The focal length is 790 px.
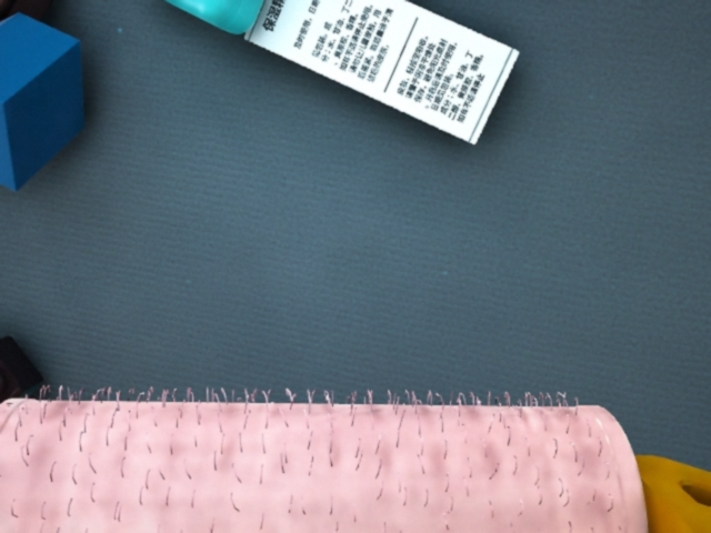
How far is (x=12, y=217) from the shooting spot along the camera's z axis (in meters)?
0.253

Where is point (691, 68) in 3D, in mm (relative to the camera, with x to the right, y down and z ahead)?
(89, -53, 211)

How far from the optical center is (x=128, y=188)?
245 millimetres

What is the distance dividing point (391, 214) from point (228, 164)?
51mm

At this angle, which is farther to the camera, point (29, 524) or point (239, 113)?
point (239, 113)

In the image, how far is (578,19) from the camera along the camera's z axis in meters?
0.214

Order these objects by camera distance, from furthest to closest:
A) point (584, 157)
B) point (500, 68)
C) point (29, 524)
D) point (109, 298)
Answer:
point (109, 298) → point (584, 157) → point (500, 68) → point (29, 524)

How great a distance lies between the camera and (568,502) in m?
0.081

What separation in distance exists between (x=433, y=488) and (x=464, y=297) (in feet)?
0.500

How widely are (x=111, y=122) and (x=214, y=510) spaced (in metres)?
0.185

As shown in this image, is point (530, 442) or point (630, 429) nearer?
point (530, 442)

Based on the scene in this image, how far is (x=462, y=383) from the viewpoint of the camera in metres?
0.236

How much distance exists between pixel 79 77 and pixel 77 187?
3.8 cm

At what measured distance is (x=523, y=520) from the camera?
81 millimetres

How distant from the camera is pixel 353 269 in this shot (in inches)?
9.25

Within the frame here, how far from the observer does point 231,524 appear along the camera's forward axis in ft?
0.260

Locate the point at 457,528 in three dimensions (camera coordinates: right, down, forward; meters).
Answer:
(0.010, 0.027, 0.080)

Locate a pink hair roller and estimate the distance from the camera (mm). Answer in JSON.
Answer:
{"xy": [473, 489], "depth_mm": 82}
